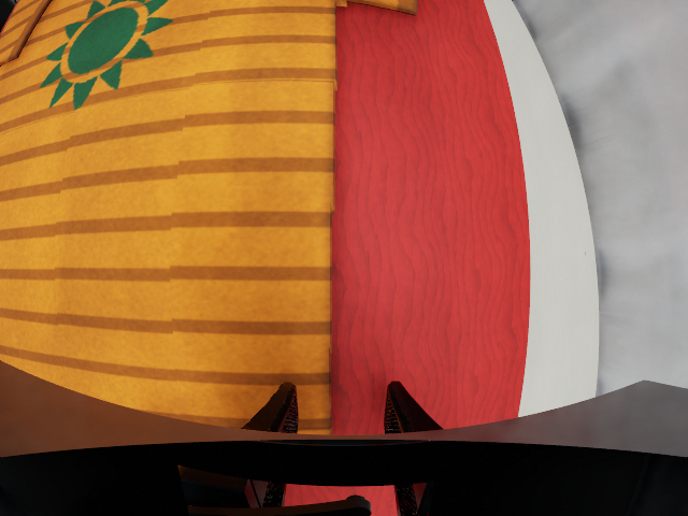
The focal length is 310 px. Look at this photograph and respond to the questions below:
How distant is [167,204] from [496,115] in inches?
7.81

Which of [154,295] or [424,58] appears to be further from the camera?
[424,58]

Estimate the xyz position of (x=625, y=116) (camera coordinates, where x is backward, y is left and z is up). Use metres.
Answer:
(-0.211, -0.300, 0.151)

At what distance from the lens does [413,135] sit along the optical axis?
159 mm

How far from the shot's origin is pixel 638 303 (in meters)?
0.24

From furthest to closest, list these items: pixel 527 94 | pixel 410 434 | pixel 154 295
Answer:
pixel 527 94 → pixel 154 295 → pixel 410 434

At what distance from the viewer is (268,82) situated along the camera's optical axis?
144 millimetres

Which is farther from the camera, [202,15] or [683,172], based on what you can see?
[683,172]

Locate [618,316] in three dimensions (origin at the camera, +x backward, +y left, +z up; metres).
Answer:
(-0.269, -0.333, -0.071)

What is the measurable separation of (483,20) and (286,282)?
233mm

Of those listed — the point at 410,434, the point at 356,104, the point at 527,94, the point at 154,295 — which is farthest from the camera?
the point at 527,94

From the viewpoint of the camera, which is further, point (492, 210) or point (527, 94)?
point (527, 94)

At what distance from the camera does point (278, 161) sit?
0.473 feet

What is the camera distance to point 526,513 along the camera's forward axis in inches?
0.60

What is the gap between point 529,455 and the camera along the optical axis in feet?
0.05

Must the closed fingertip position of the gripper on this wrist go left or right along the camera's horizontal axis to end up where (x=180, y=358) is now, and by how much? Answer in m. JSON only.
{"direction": "left", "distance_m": 0.082}

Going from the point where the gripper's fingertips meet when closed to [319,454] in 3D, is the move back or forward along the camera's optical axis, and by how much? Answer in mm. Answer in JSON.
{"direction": "back", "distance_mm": 113}

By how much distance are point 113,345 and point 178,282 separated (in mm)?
56

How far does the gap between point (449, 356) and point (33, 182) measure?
275 mm

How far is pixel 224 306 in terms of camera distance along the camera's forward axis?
5.51 inches

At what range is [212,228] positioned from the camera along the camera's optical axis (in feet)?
0.46

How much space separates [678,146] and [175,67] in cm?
41.3

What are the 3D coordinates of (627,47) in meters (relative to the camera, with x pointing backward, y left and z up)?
(-0.173, -0.295, 0.219)

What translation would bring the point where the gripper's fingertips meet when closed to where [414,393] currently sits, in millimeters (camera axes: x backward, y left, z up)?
(-29, -40, -12)

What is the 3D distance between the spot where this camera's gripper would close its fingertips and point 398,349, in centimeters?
4.3

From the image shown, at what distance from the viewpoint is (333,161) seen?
0.489ft
